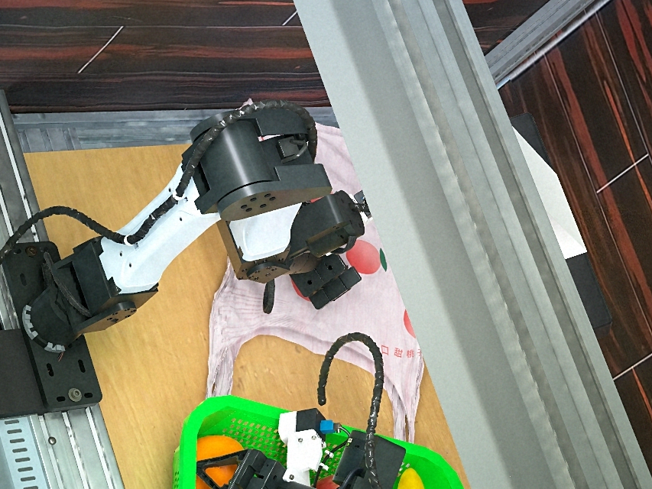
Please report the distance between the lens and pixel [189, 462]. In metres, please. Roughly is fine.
2.1 m.

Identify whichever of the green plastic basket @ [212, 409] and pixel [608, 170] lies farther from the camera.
Pixel [608, 170] is more distant.

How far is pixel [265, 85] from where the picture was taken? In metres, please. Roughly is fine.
Somewhere near 2.5 m.

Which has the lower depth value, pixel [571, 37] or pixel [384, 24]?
I'd say pixel [384, 24].

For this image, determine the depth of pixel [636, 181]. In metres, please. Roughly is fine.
2.5 m from the camera.

